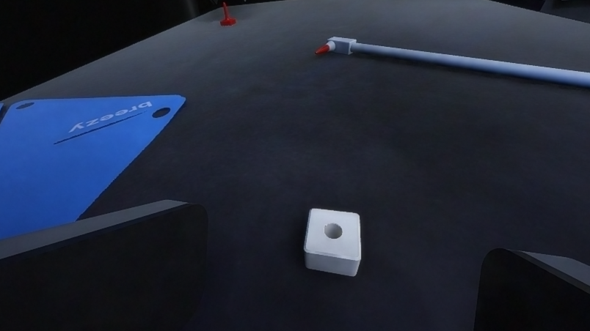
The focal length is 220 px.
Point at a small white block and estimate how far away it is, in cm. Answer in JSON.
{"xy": [333, 242], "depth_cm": 6.8}
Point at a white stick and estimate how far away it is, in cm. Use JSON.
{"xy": [568, 75], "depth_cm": 14.0}
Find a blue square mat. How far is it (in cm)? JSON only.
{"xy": [45, 175], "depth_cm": 12.8}
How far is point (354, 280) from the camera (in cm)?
7.1
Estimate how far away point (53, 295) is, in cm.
2.1
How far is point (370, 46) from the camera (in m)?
0.217
